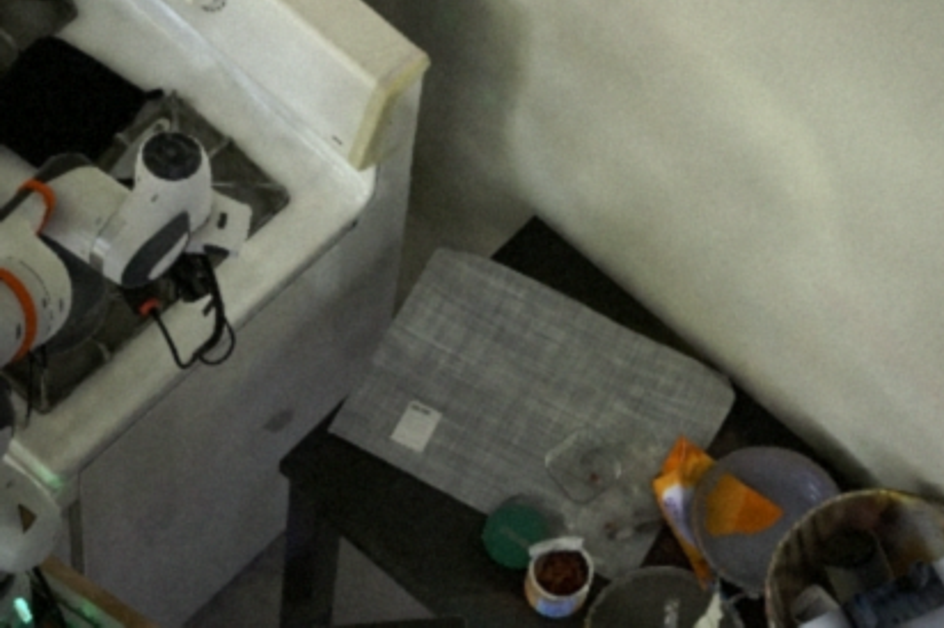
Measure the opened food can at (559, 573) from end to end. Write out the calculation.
Physical size ≈ 9.9 cm
Endpoints: (559, 539), (559, 616)
Size in the image = 616 - 539 = 77 px
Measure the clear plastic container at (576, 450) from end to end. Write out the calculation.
Physical size ≈ 8.9 cm
Endpoints: (562, 437), (603, 492)
Size in the image = √((603 - 562)² + (492 - 437)²) = 69 px
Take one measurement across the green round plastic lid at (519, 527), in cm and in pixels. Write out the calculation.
Physical size ≈ 8.6 cm
Endpoints: (495, 560), (534, 509)
Size in the image = √((534 - 495)² + (560 - 509)²) = 64 px
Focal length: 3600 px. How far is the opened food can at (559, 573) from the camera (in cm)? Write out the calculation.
Distance = focal length · physical size / size in the image = 3600 · 9.9 / 77 = 462.9 cm
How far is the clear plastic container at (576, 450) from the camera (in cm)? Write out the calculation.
Distance = focal length · physical size / size in the image = 3600 · 8.9 / 69 = 464.3 cm
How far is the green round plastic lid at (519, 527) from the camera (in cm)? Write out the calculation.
Distance = focal length · physical size / size in the image = 3600 · 8.6 / 64 = 483.8 cm
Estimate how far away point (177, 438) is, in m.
4.69
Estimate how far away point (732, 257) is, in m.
4.56
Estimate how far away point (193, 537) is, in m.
5.05
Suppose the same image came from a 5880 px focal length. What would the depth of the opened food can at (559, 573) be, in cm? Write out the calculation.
Distance = focal length · physical size / size in the image = 5880 · 9.9 / 77 = 756.0 cm
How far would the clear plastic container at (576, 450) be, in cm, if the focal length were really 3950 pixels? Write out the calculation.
Distance = focal length · physical size / size in the image = 3950 · 8.9 / 69 = 509.5 cm
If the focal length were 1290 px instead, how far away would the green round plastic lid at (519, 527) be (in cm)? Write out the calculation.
Distance = focal length · physical size / size in the image = 1290 · 8.6 / 64 = 173.3 cm
